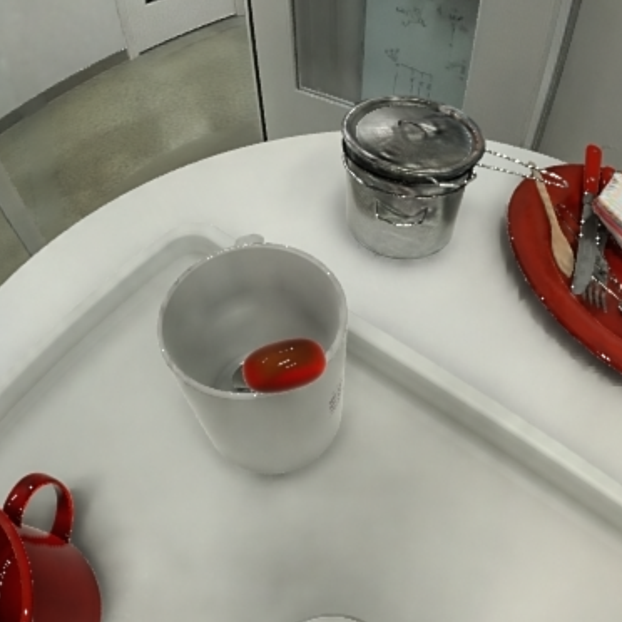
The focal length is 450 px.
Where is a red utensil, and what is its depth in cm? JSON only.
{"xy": [278, 360], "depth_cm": 8.9}
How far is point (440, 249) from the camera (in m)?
0.335
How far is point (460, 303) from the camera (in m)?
0.314
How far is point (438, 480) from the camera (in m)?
0.244
